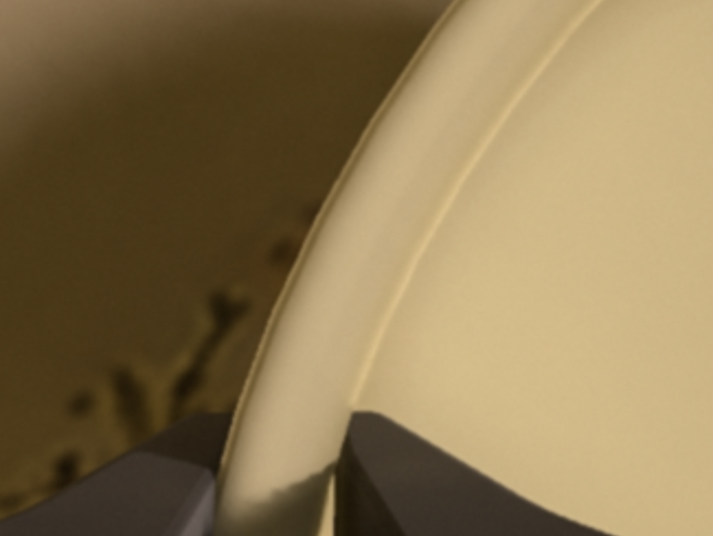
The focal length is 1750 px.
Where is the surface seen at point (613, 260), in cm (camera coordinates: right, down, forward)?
(1.9, -0.1, 12.8)

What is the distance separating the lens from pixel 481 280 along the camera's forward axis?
0.407 ft

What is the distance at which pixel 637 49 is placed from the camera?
0.123 m

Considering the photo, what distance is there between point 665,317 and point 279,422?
2.30 inches

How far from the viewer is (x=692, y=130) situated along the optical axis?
127mm

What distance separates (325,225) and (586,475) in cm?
6.1

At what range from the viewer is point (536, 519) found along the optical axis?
6.9 centimetres

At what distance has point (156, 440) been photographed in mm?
91

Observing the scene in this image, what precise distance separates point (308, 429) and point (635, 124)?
0.052m

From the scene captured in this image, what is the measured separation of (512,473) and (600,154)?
2.5 centimetres

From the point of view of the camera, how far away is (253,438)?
0.080 metres

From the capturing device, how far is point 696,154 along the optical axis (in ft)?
0.419

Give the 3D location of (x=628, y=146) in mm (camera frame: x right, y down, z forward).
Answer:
(19, -9, 125)

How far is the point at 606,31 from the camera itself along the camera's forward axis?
4.75 inches

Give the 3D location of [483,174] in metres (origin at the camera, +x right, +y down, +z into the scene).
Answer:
(0.009, -0.006, 0.121)

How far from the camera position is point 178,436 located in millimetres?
92
